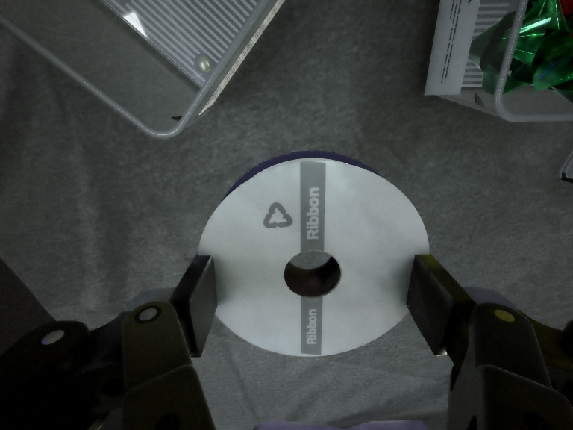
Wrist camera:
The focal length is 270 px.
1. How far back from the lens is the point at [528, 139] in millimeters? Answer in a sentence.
The camera depth at the point at [528, 139] is 171 mm.
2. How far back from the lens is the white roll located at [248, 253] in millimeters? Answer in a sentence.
The camera depth at the white roll located at [248, 253] is 93 mm.
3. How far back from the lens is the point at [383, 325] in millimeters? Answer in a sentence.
The camera depth at the point at [383, 325] is 105 mm.
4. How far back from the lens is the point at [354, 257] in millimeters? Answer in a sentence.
The camera depth at the point at [354, 257] is 93 mm.
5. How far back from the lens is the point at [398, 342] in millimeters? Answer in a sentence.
The camera depth at the point at [398, 342] is 243 mm.
